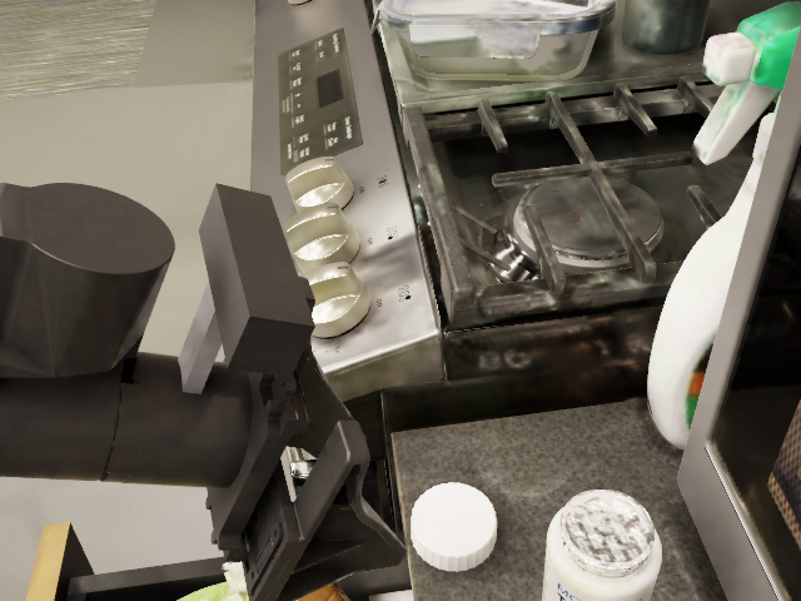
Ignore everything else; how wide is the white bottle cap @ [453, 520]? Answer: Around 5.1 cm, I'd say.
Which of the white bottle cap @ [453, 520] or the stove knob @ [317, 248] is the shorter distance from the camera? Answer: The white bottle cap is closer to the camera.
